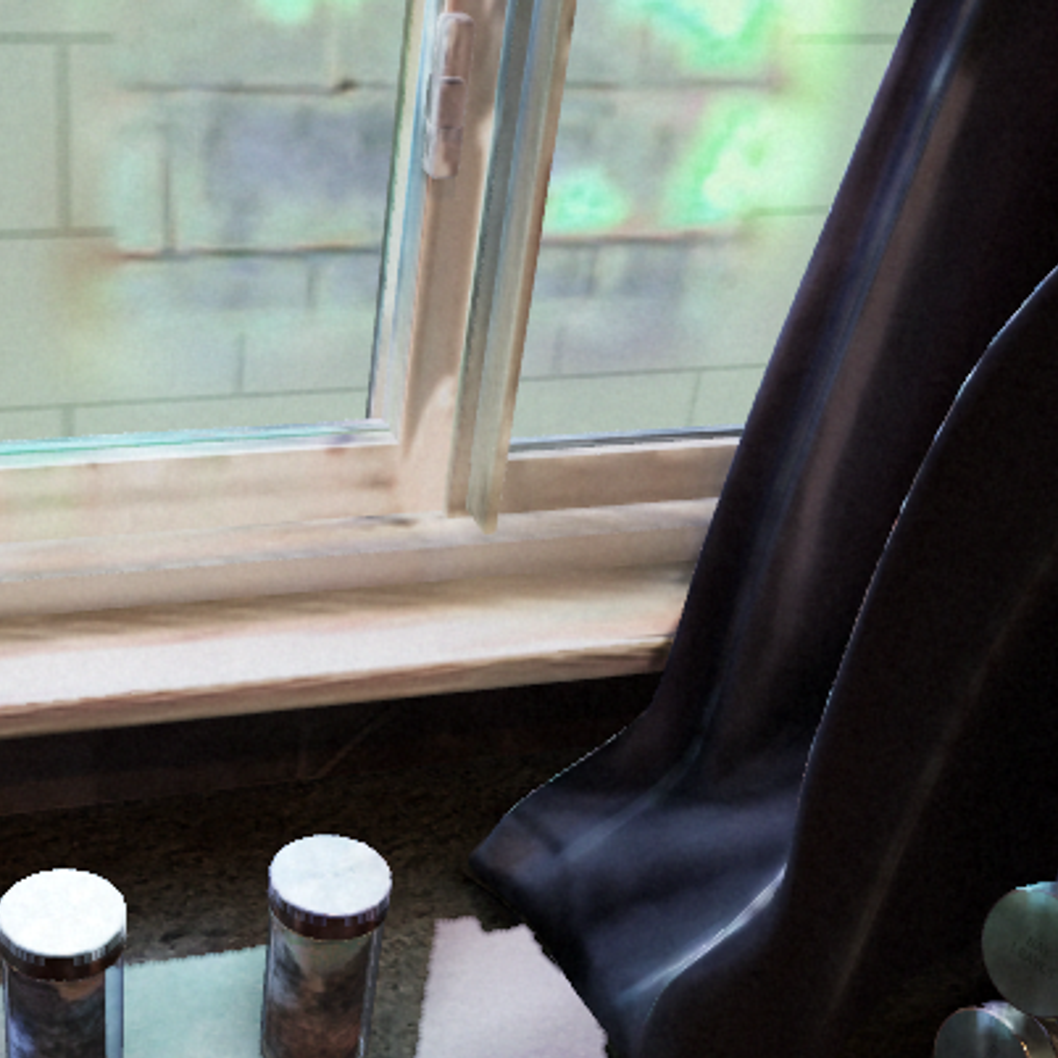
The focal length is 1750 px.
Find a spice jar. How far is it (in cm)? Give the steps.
Position in the image: (82, 959)
Endpoints: (3, 1000), (123, 1000)
Apparent span = 123 - 3 = 120 px
Physical span: about 4.2 cm
Depth = focal length * physical span / apparent span = 1750 * 4.2 / 120 = 61.2 cm
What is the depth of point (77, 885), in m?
0.619
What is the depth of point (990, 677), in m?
0.712
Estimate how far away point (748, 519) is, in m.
0.770
